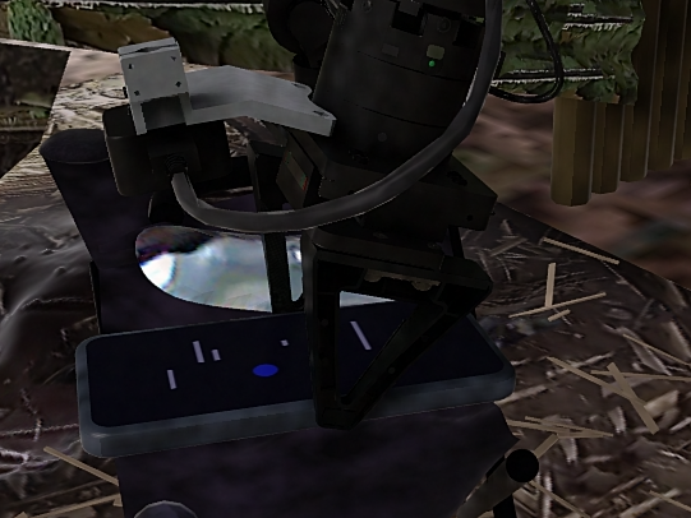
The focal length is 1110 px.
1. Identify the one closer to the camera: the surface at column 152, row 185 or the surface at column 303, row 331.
surface at column 152, row 185
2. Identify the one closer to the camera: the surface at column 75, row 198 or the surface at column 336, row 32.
surface at column 336, row 32
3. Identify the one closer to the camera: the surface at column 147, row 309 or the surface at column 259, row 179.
surface at column 259, row 179
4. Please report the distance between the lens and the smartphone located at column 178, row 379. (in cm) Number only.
43.3
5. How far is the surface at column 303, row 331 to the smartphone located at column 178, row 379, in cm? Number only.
6.1
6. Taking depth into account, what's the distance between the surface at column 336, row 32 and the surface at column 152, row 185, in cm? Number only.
8.6
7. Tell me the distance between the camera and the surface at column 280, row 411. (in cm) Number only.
41.3
